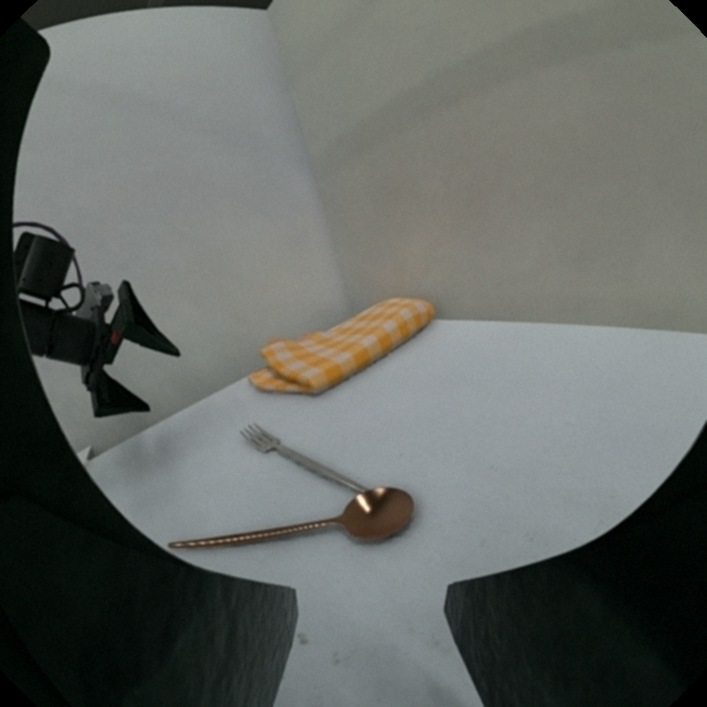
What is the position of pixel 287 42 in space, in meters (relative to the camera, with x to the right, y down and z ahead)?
(-0.177, -0.837, 0.584)

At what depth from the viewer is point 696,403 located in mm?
168

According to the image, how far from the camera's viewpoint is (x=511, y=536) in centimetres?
16.0

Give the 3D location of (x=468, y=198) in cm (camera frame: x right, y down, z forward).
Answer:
(19.4, -26.3, 48.8)

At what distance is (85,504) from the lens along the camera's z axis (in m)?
0.017

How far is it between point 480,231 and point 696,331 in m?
0.385

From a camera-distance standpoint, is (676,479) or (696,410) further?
(696,410)

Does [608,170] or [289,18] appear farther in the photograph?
[289,18]

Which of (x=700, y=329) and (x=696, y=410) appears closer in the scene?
(x=696, y=410)

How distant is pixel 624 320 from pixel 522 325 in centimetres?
16.6

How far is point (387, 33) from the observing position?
0.405 meters

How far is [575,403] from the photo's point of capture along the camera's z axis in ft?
0.817

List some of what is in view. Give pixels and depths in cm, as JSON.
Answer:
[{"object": "silver utensil", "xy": [324, 469], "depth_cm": 27.2}, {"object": "copper spoon", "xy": [359, 516], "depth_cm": 21.4}]

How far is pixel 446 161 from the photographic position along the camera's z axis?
18.96 inches

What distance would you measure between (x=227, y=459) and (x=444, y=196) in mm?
538

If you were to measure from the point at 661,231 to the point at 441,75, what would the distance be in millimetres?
417

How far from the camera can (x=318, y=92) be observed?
0.610 meters

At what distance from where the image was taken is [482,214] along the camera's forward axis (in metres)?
0.481
